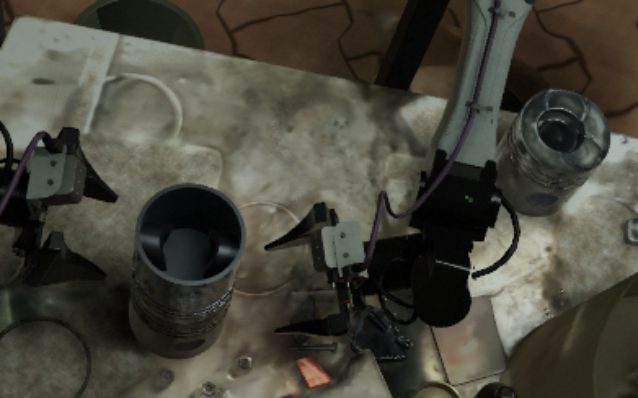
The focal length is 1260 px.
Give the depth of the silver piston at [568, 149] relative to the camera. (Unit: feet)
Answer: 4.8
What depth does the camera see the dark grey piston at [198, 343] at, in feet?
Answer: 4.5
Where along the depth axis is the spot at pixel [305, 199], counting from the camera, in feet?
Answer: 4.9
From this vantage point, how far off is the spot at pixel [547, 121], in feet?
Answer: 4.8
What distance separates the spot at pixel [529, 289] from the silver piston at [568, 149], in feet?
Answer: 0.6
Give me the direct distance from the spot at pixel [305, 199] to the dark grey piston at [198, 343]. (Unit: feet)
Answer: 0.8
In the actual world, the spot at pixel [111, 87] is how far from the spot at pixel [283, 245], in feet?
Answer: 1.1
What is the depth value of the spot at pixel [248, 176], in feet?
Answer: 4.9
